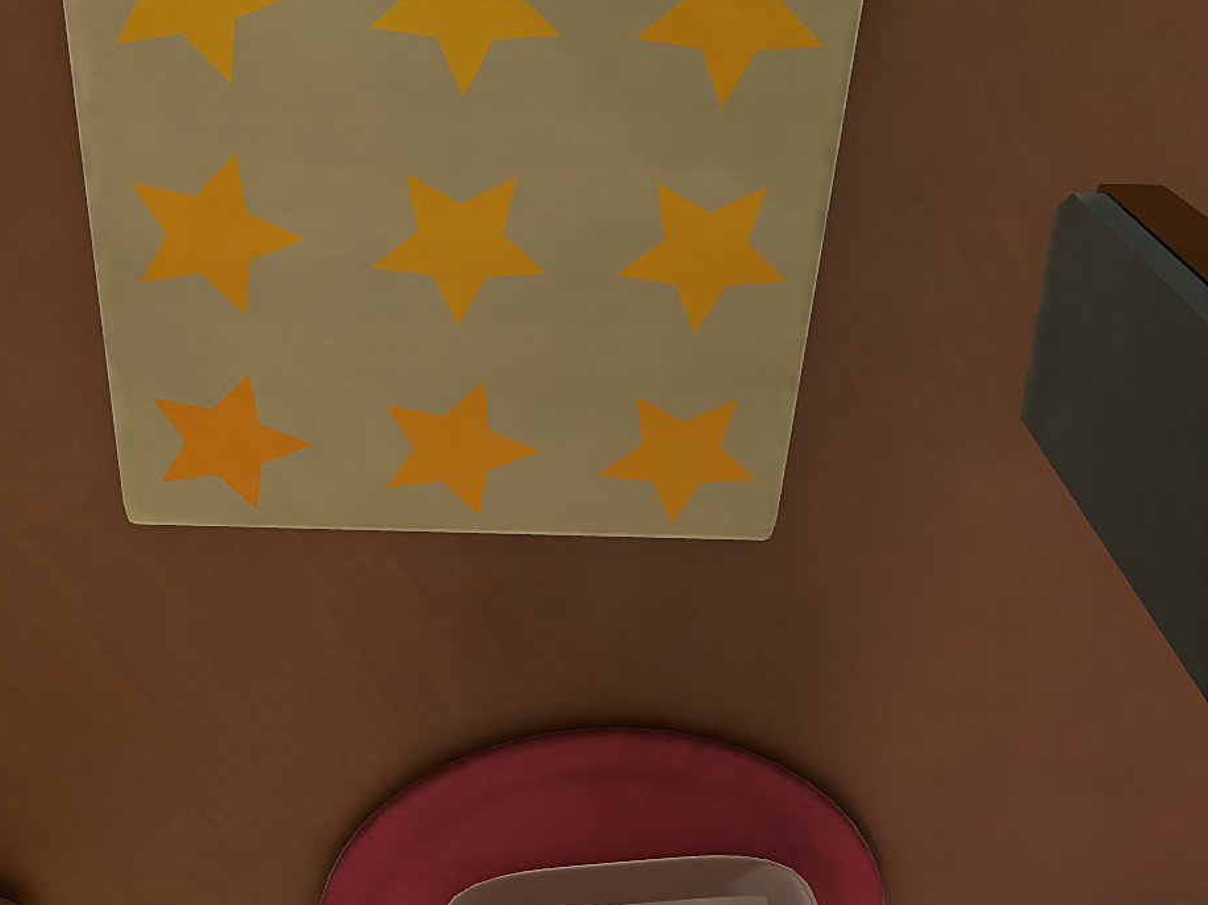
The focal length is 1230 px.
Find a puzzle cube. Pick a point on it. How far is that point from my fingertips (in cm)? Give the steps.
Where the fingertips would meet: at (492, 284), depth: about 7.9 cm
Puzzle cube: at (578, 126), depth: about 8.4 cm
Ahead = object depth - fingertip depth = 8.4 - 7.9 = 0.5 cm
Right of the fingertips: about 0.6 cm
Down from the fingertips: about -1.1 cm
Distance = sqrt(ahead^2 + right^2 + down^2) = sqrt(0.5^2 + 0.6^2 + (-1.1)^2) = 1.3 cm
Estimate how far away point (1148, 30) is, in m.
0.137
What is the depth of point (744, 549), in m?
0.168
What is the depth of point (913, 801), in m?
0.190
